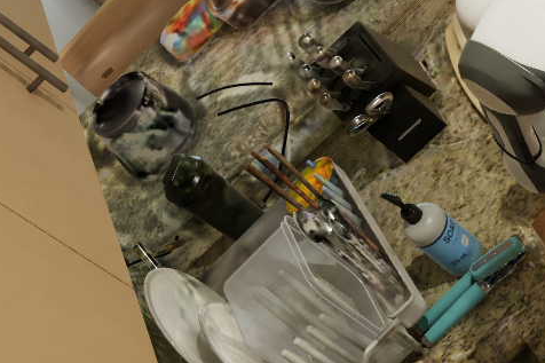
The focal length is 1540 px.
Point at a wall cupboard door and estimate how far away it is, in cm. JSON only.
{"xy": [47, 179], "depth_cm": 182.1}
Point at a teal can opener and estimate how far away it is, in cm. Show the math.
Pixel: (503, 253)
Endpoints: (417, 334), (523, 243)
Apparent size = √((523 − 417)² + (334 − 243)²) = 140 px
Actual size ≈ 21.6 cm
Distance = focal length × actual size ÷ apparent size = 1540 × 21.6 ÷ 140 = 237.6 cm
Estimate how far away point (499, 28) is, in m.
1.580
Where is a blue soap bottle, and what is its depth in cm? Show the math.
Pixel: (450, 239)
Endpoints: (428, 255), (456, 221)
Apparent size = √((456 − 428)² + (255 − 221)²) = 44 px
Actual size ≈ 6.6 cm
Distance = focal length × actual size ÷ apparent size = 1540 × 6.6 ÷ 44 = 231.0 cm
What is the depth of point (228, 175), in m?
2.683
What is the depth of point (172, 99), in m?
2.792
